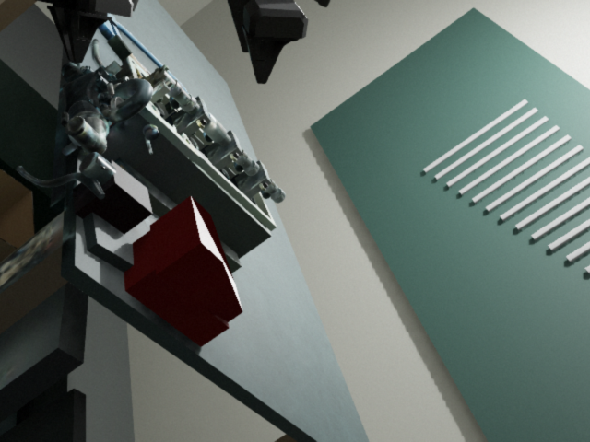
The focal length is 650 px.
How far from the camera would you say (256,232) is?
1.112m

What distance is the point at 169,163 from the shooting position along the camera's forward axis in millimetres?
958

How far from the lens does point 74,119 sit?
2.629 ft

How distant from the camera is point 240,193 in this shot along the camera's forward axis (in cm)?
105.7

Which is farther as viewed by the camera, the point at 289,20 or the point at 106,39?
the point at 106,39

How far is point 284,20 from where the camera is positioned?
25.93 inches

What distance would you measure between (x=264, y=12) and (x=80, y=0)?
317mm

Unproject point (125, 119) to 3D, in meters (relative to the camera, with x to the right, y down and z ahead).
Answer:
(-0.223, -0.134, 0.852)

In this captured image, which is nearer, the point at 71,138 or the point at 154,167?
the point at 71,138

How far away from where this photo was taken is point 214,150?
1.061 metres

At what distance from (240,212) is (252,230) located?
0.051 metres

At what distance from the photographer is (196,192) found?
1012mm

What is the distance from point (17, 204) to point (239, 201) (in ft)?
2.871

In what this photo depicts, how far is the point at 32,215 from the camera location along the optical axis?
1.616 meters

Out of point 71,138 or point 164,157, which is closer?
point 71,138

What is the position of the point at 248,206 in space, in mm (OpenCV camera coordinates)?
(-78, -24, 1084)

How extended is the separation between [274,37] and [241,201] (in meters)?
0.437
